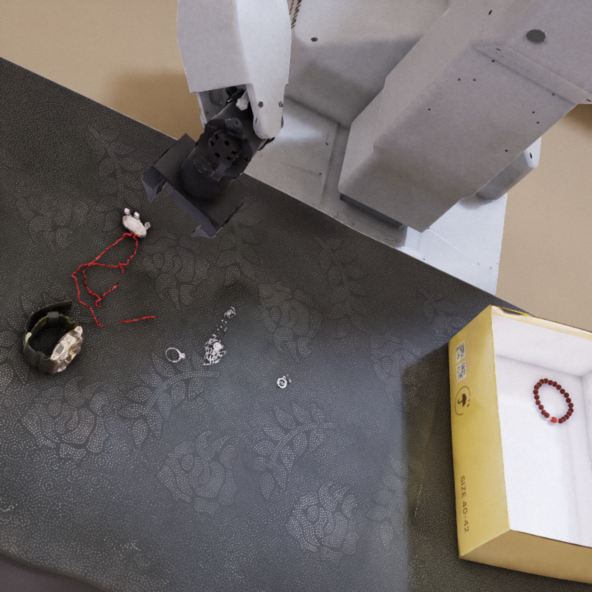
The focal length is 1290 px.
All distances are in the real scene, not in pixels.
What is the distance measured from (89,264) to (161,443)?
9.35 inches

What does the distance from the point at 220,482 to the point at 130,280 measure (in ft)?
0.891

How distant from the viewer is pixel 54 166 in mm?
1599

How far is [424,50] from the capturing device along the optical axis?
191.3 centimetres

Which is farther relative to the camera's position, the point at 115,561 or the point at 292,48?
the point at 292,48

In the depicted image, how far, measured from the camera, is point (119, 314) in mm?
1548

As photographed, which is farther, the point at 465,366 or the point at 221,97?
the point at 465,366

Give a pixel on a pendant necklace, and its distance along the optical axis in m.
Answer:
(129, 220), 1.606 m

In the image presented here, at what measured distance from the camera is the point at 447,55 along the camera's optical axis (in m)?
1.812

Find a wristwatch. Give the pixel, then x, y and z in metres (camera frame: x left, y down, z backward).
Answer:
(65,345), at (0.258, 0.056, -1.442)

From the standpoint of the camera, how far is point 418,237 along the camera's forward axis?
2134mm

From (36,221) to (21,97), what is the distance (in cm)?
17.8

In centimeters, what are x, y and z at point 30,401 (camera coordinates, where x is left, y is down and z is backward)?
(29.7, 11.9, -144.2)

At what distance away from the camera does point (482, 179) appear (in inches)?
77.22

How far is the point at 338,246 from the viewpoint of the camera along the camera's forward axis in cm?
176.3

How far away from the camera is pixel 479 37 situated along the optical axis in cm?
172.4

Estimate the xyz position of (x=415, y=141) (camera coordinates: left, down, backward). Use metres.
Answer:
(-0.177, -0.230, -1.920)

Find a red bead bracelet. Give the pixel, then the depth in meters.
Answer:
(570, 414), 1.816 meters

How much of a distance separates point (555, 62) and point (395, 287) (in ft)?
1.211

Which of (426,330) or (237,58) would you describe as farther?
(426,330)
